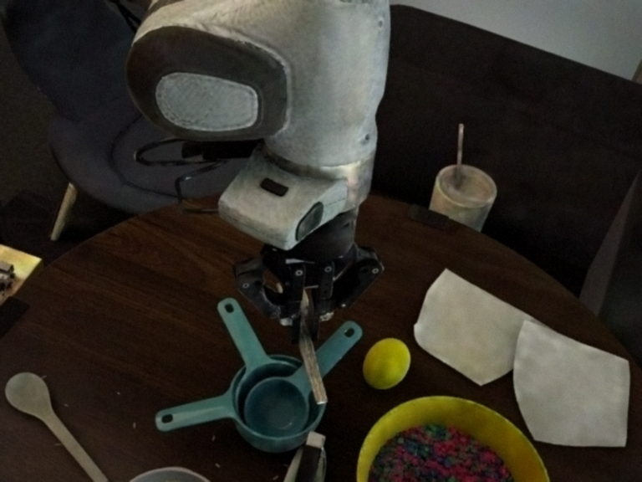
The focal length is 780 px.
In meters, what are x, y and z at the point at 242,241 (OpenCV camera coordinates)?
(-0.095, 0.001, 0.943)

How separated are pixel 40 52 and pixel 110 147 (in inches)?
12.08

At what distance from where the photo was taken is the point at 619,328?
135.0 cm

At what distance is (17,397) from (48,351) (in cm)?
6.0

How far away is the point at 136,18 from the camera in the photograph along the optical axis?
636 mm

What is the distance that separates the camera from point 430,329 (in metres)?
0.881

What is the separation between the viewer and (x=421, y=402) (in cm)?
74.9

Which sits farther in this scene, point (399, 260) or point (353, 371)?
point (399, 260)

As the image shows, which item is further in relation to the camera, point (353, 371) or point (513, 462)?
point (353, 371)

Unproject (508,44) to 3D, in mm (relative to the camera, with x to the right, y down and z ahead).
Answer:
(446, -465, 1863)

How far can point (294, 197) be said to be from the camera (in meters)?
0.560

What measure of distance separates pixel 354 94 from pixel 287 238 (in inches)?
4.32

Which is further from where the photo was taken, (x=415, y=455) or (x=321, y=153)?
(x=415, y=455)

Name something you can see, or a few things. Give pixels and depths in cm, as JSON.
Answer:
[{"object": "white paper", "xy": [490, 322], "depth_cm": 90.0}, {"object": "yellow bowl", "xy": [535, 471], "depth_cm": 72.0}, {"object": "small colorful pellets", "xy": [410, 453], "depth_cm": 73.8}, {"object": "tumbler", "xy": [456, 195], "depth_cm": 175.2}, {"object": "large teal measuring cup", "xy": [191, 417], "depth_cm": 72.2}]

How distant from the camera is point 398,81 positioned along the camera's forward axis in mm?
1836

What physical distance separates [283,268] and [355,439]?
0.729 feet

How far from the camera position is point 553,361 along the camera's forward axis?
867 millimetres

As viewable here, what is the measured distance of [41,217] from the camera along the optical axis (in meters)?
2.349
